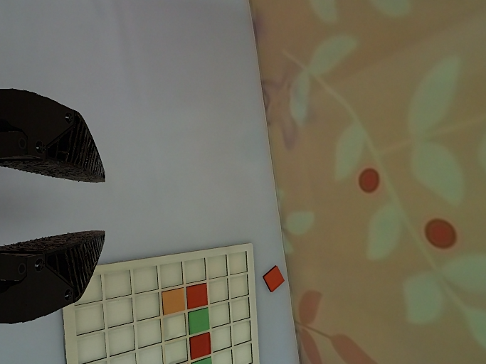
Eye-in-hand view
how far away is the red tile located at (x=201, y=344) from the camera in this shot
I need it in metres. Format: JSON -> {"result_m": 0.38}
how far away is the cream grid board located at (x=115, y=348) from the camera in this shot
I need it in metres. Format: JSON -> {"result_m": 0.34}
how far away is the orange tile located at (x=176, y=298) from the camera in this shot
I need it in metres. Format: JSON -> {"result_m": 0.37}
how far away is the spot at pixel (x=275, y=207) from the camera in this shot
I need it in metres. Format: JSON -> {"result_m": 0.45}
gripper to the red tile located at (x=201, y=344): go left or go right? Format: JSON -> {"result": "right"}
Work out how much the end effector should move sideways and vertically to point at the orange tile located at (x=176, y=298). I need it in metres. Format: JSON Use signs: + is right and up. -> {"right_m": 0.00, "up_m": -0.10}
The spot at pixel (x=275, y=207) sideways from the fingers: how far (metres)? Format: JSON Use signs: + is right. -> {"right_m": 0.12}
